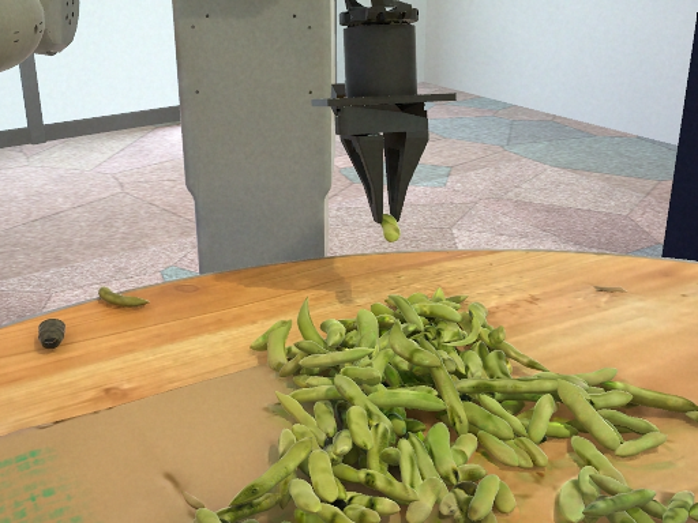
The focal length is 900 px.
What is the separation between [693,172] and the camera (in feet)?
7.574

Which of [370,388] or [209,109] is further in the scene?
[209,109]

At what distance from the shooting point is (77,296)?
8.278 feet

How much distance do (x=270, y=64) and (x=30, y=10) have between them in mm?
271

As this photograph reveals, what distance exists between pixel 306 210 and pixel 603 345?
52.8 cm

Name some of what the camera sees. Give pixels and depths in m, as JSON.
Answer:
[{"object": "dark tapered tube", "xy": [55, 335], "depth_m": 0.672}, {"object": "green bean pod", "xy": [390, 233], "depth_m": 0.708}]

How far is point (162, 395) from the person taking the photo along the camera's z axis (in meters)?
0.605

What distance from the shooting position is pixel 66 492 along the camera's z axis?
0.510 m

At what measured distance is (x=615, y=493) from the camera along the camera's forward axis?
498 mm

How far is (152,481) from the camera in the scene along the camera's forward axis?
0.519m

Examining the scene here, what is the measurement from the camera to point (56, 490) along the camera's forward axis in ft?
1.676

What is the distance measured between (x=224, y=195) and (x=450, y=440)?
63.3cm

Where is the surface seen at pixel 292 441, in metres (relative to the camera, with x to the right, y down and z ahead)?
(-0.033, 0.106, 0.526)

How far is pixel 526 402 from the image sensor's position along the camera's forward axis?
0.608 meters

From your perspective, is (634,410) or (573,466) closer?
(573,466)

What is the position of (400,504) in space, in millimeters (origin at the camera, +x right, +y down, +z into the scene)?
(29, 136, 500)

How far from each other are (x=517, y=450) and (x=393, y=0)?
339mm

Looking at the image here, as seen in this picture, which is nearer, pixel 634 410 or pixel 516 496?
pixel 516 496
